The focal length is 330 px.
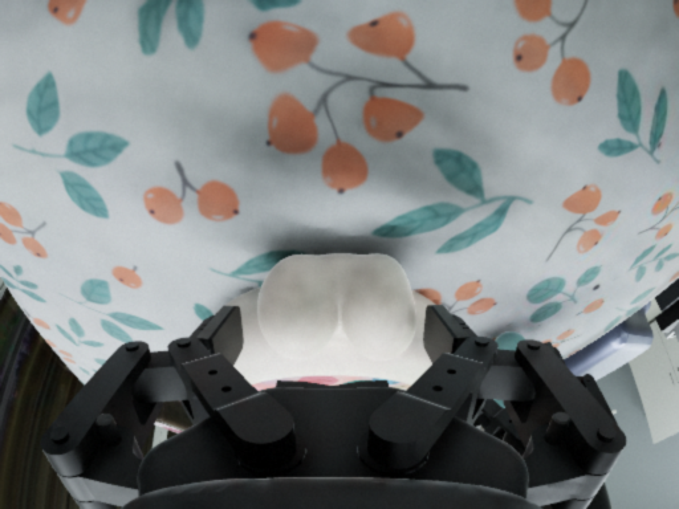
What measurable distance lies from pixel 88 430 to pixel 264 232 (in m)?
0.12

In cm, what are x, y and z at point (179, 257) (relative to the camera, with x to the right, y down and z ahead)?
(-9.2, 0.2, 17.5)

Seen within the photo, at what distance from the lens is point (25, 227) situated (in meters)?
0.15

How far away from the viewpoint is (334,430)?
66mm

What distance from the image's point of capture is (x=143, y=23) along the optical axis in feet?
0.26

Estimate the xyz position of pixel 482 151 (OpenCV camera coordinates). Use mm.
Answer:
(62, -44, 128)

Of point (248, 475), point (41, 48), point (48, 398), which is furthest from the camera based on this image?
point (48, 398)

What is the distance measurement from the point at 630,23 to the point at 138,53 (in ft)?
0.64

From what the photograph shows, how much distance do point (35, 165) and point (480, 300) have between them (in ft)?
0.96

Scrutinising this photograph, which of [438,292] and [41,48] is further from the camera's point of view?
[438,292]

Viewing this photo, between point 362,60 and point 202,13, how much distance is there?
58 mm

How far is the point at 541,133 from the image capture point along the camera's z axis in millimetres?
119

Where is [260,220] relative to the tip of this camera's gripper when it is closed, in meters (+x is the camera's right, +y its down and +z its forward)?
(-0.035, -0.048, 0.004)

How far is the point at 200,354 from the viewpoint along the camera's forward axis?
9.5cm

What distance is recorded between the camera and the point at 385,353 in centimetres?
13.7

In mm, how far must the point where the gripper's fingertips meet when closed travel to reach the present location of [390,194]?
65

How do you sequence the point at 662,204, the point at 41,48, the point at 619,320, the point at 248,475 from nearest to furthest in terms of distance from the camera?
the point at 248,475 < the point at 41,48 < the point at 662,204 < the point at 619,320

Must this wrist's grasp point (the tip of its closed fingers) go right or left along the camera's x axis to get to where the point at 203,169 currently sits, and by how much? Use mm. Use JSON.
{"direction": "left", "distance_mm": 56}

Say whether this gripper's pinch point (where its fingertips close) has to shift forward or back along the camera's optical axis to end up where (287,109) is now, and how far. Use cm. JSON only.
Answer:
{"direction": "back", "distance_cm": 3.9}

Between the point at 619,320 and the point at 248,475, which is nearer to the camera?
the point at 248,475

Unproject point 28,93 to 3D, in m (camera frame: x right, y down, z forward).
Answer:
(-0.140, -0.072, 0.087)

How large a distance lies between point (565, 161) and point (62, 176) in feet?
0.83

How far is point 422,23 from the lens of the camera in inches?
3.50

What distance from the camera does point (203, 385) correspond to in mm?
71

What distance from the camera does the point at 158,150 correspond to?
122 millimetres

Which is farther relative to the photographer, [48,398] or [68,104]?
[48,398]

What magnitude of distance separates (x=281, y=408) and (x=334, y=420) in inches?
0.59
